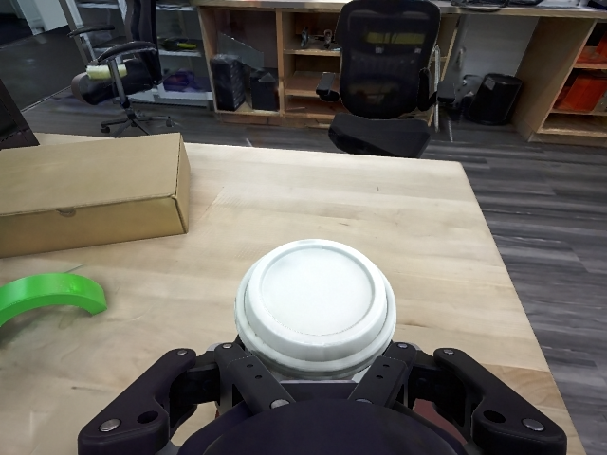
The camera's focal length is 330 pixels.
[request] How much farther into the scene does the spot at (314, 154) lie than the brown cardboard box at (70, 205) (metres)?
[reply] 0.281
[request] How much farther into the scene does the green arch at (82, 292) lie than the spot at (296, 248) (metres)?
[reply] 0.243
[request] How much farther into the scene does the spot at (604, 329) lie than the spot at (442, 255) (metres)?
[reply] 0.879
